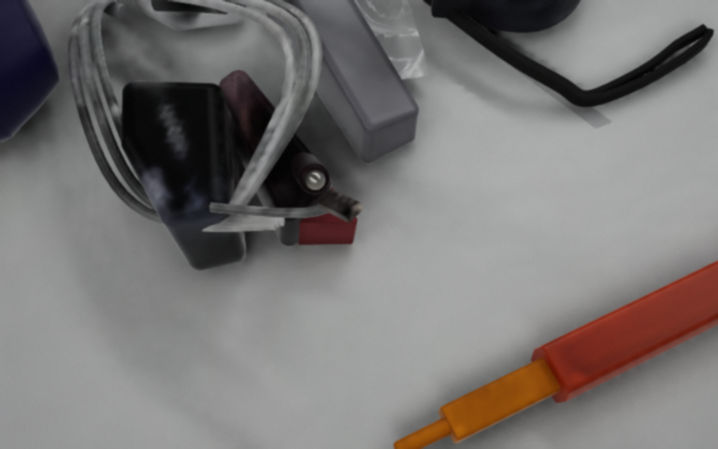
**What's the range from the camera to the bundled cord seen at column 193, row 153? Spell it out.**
Twenty-six centimetres.

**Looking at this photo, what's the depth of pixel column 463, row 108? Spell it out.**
Thirty-three centimetres.

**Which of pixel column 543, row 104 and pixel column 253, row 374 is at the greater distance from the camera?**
Pixel column 543, row 104.

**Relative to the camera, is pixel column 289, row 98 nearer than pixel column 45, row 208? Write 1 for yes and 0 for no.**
1

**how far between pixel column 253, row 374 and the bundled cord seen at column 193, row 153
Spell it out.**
Eight centimetres.

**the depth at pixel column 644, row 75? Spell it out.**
Thirty-three centimetres.

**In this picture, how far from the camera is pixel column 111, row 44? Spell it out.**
Thirty-three centimetres.

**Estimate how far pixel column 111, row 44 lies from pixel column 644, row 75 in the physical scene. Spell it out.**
Twenty-two centimetres.

